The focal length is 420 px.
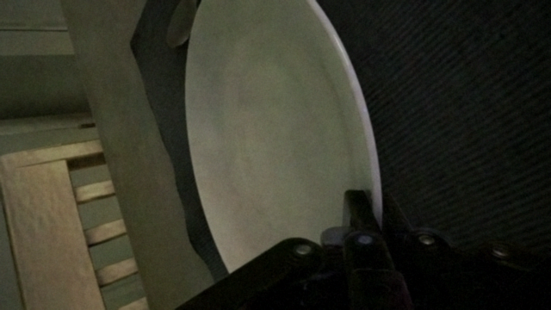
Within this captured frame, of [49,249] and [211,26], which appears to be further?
[49,249]

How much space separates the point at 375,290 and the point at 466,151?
0.323 feet

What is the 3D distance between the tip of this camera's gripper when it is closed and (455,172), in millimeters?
41

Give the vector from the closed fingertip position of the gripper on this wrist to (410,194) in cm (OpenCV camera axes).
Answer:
(2.6, -0.5, 2.4)

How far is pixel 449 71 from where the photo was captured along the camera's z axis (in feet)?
0.553

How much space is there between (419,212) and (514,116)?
5.9 centimetres

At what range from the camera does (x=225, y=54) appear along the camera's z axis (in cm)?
25.9

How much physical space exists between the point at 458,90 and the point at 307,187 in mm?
81

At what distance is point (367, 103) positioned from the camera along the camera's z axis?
0.204m

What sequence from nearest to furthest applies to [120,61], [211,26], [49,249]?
[211,26], [120,61], [49,249]

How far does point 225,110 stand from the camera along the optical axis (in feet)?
0.915

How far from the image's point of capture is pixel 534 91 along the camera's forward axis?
0.478ft

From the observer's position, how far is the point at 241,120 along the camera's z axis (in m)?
0.261

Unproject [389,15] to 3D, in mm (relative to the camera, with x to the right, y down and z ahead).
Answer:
(50, -61, 187)

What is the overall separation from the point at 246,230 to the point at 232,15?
0.136 meters

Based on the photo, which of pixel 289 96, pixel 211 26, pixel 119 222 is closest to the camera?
pixel 289 96

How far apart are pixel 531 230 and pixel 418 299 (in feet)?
0.222

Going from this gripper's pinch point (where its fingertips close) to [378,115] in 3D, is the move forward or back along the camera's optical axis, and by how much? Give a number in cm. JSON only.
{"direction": "forward", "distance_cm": 3.2}

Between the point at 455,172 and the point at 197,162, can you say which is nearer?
the point at 455,172

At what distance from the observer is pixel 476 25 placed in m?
0.157

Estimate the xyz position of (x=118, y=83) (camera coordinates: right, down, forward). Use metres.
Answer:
(-0.184, -0.084, 0.495)

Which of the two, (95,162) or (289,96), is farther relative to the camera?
(95,162)

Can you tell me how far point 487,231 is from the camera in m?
0.167

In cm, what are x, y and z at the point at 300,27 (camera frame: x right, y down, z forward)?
(1.1, -5.5, 18.3)

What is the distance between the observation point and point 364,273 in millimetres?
98

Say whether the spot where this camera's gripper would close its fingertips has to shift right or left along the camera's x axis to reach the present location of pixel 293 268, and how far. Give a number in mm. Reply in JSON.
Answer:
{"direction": "left", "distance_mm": 31}

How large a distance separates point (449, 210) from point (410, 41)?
7.3 centimetres
